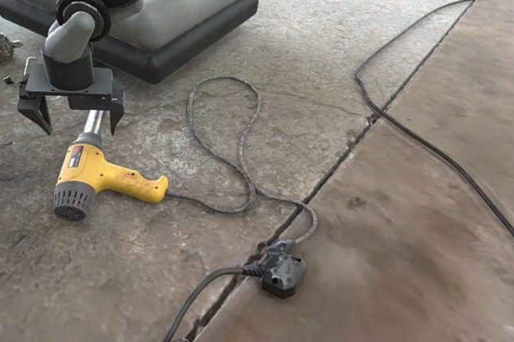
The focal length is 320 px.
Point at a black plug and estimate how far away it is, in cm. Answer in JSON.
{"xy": [279, 281], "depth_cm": 43.9}
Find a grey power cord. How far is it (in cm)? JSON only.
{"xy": [247, 177], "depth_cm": 58.8}
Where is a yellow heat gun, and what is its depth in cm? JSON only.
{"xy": [87, 173], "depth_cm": 50.7}
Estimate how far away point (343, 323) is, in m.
0.435
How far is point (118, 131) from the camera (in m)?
0.646
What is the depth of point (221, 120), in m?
0.704
